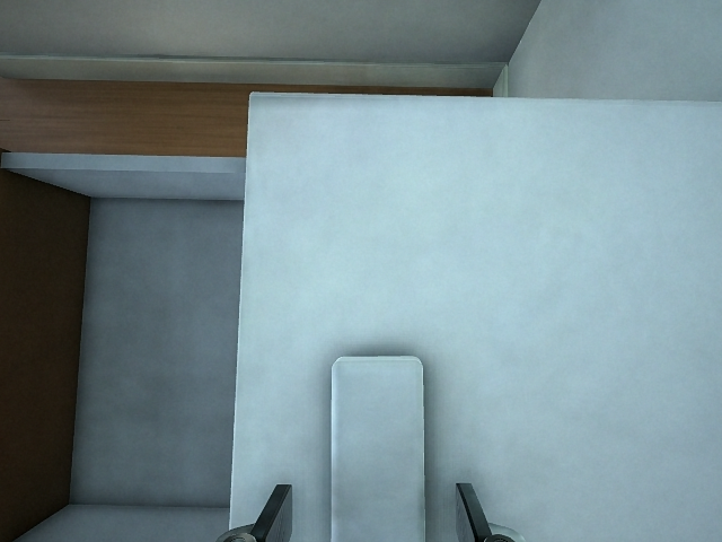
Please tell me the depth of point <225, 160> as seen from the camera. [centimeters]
Approximately 24.2 centimeters
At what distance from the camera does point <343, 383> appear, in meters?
Approximately 0.166 meters
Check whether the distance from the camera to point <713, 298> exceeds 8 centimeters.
Yes
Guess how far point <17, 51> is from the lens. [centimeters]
Approximately 82.9 centimeters
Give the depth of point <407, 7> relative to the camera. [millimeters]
Approximately 623 millimeters
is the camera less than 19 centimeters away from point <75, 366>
No
